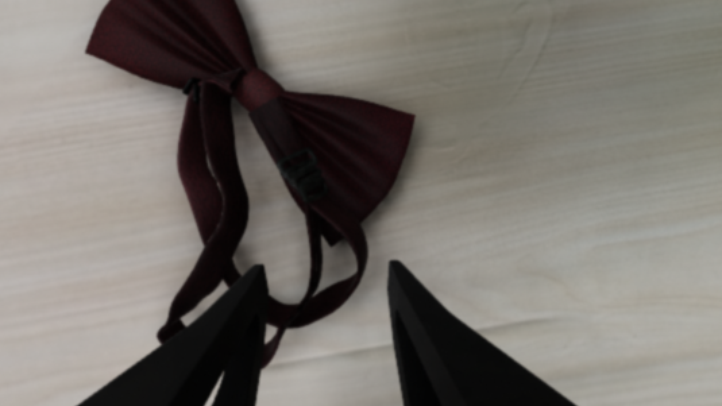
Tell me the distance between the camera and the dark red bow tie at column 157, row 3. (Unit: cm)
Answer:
11.5
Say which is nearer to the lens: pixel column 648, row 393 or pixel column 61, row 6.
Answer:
pixel column 61, row 6
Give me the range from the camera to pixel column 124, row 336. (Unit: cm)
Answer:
14.6
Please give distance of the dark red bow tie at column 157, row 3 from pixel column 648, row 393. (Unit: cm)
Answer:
26.1
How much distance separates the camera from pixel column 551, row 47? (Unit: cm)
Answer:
14.0
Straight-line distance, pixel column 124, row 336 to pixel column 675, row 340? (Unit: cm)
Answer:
24.4
